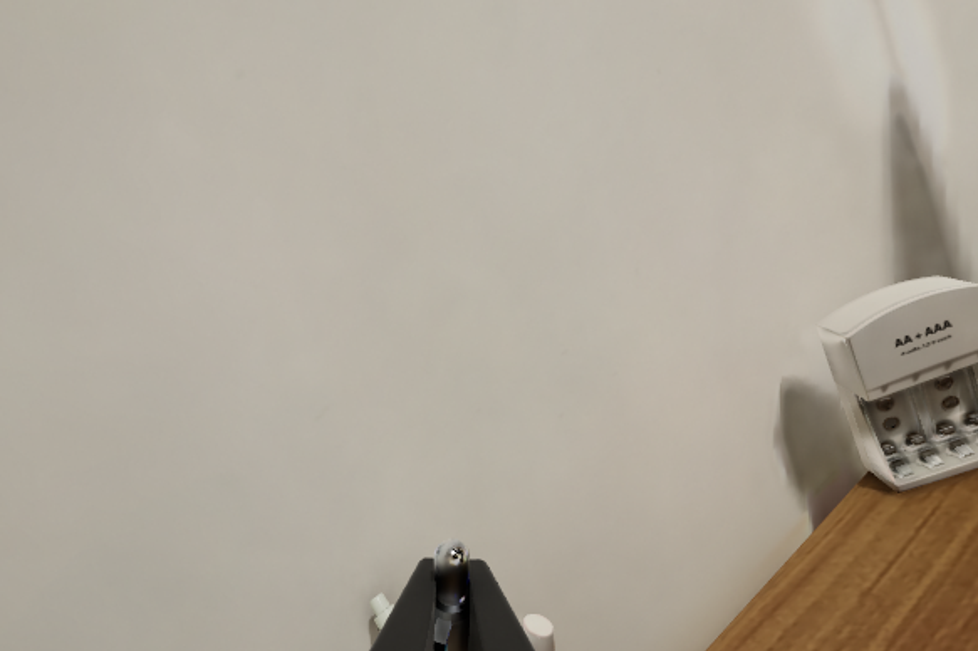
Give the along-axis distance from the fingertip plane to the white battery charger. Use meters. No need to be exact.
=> 0.17 meters
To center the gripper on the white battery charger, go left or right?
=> right
